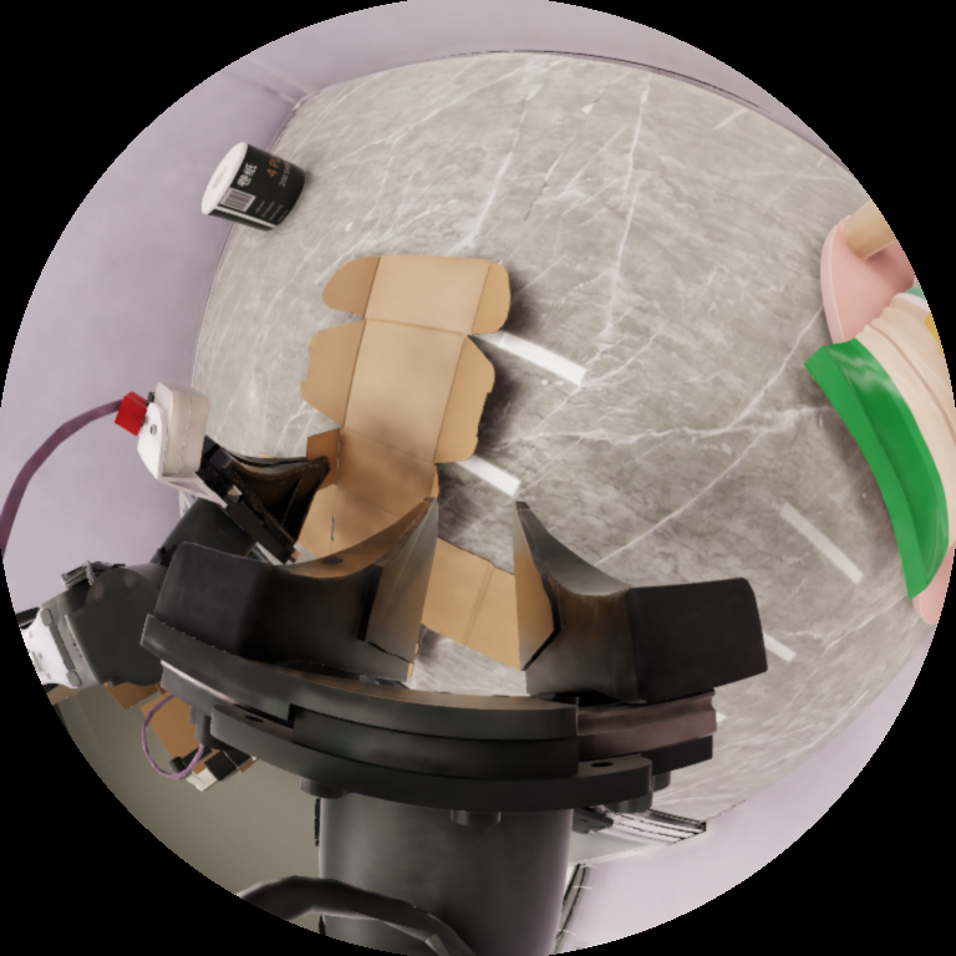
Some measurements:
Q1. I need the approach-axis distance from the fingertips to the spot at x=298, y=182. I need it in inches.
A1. Roughly 13.7 in.

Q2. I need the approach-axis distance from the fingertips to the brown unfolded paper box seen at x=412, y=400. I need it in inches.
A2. Roughly 4.5 in.

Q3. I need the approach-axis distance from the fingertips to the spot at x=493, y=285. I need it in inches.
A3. Roughly 5.7 in.

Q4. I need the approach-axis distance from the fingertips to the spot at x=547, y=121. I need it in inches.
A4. Roughly 10.3 in.

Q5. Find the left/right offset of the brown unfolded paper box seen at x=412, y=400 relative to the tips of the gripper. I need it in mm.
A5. Roughly 56 mm to the left.

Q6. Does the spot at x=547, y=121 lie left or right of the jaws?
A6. It's right for the spot at x=547, y=121.

